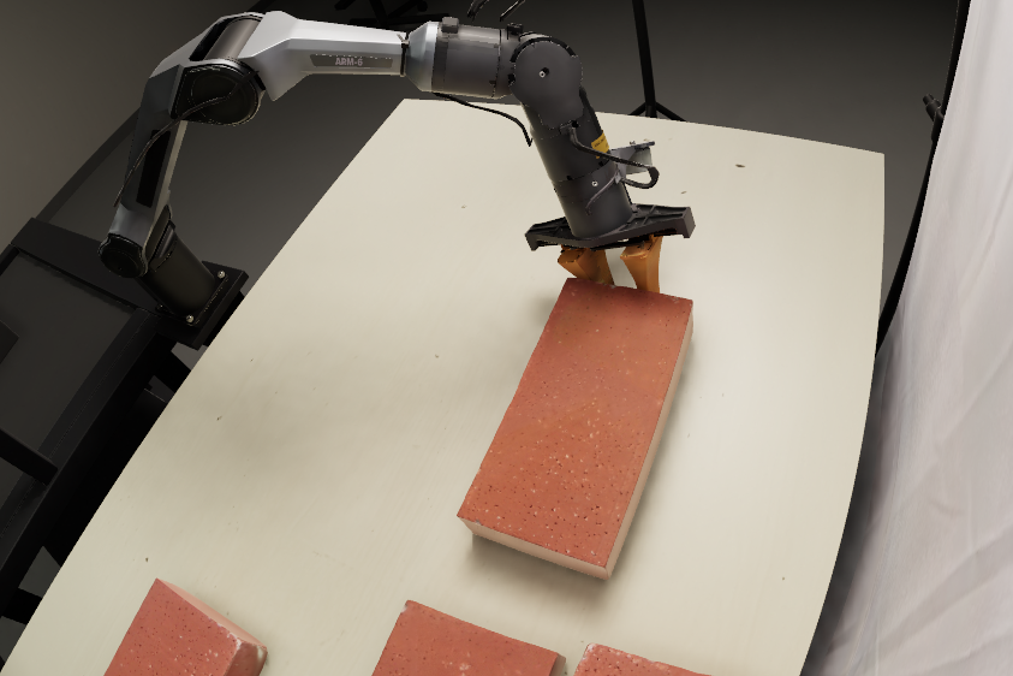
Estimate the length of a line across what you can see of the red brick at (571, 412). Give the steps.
Actual span ~ 12.4 cm
Edge pixels: (515, 391), (658, 445)
Span in the image = sqrt((658 - 515)**2 + (445 - 391)**2) = 153 px
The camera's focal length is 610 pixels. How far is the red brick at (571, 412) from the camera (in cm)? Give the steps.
Depth = focal length * actual span / span in the image = 610 * 12.4 / 153 = 49.4 cm
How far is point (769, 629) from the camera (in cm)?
35.1
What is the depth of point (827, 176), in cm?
59.4
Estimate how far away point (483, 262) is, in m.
0.666
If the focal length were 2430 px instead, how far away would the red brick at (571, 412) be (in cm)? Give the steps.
Depth = focal length * actual span / span in the image = 2430 * 12.4 / 153 = 196.9 cm
